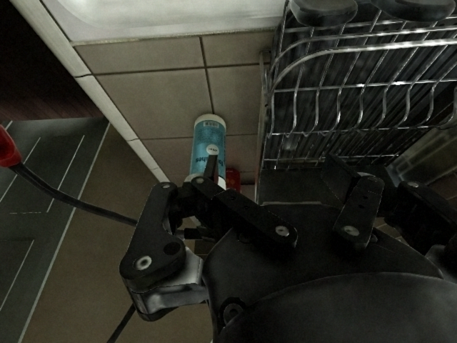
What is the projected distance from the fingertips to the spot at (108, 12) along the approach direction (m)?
About 0.143 m along the axis.
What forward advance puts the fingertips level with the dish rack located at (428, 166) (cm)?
15.7 cm more.
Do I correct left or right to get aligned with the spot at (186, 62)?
Easy: left.
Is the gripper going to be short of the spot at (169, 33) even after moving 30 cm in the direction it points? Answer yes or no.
No
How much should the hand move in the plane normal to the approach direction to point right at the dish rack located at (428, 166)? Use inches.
It's 13.0 in to the right and 3.5 in down.
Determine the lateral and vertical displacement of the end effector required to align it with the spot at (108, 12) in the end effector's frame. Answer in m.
To center the spot at (108, 12) on the tool axis, the gripper moves 0.180 m to the left and 0.128 m up.
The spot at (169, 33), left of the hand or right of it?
left
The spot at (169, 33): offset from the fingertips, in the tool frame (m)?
The fingertips will meet the spot at (169, 33) after a gripper-frame move of 0.110 m to the left, 0.108 m up and 0.149 m forward.
